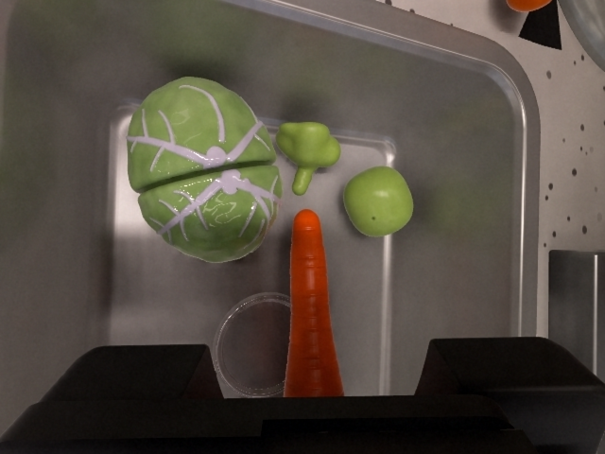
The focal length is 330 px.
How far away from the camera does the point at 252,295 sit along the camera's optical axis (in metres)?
0.160

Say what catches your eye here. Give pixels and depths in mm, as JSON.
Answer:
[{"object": "green cabbage", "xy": [216, 181], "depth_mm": 103}, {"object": "orange carrot", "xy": [307, 361], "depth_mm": 134}, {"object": "green vegetable", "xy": [317, 146], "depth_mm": 149}, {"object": "green round fruit", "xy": [378, 193], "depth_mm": 152}]

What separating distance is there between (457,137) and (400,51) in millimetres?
62

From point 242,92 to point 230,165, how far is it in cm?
4.6

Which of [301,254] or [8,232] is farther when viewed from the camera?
[301,254]

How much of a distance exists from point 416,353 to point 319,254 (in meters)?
0.082

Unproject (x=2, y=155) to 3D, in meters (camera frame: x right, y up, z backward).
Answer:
(-0.065, 0.016, -0.072)

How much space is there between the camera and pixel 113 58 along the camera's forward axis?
0.366ft

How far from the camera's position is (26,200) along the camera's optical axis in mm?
82

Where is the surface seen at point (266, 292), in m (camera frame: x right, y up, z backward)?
(-0.018, -0.033, -0.163)

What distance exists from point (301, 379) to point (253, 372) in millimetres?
37

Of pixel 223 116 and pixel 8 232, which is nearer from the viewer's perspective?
pixel 8 232

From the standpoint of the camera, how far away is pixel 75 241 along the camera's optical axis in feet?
0.375

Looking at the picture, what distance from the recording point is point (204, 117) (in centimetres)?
10.4

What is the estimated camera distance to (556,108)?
146 mm

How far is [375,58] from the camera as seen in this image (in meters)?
0.116

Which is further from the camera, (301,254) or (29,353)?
(301,254)

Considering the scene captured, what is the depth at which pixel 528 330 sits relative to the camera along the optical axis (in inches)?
5.14
